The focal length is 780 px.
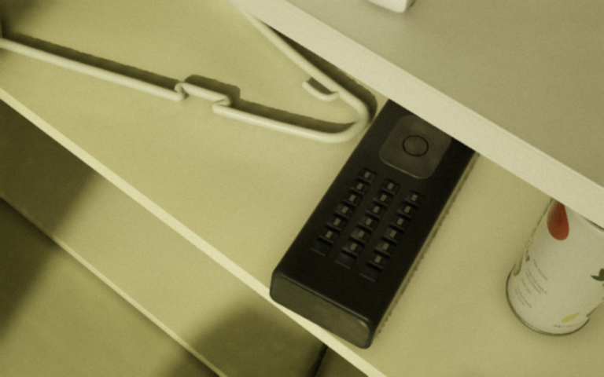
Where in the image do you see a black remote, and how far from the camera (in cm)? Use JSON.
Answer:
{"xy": [372, 240], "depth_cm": 35.4}

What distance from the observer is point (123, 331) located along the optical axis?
56.1 centimetres

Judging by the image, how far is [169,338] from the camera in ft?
1.835

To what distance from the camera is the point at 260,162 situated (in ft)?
1.333

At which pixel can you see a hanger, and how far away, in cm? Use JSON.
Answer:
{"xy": [222, 107], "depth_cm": 41.8}

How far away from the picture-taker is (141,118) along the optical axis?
419mm

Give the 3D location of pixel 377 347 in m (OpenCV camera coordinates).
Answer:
(0.034, 0.072, 0.352)

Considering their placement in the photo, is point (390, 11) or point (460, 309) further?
point (460, 309)

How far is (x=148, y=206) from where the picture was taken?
0.398 meters

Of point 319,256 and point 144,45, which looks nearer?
point 319,256

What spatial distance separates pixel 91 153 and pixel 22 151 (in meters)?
0.252

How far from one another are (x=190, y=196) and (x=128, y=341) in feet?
0.679

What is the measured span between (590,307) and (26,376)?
0.385 m

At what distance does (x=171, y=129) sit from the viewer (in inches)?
16.35

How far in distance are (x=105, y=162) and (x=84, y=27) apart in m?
0.100

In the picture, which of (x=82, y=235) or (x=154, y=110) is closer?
(x=154, y=110)

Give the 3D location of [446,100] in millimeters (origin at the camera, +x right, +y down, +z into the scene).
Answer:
(36, -22, 196)

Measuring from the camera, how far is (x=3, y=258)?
0.590m

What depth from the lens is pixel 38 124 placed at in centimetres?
42.4
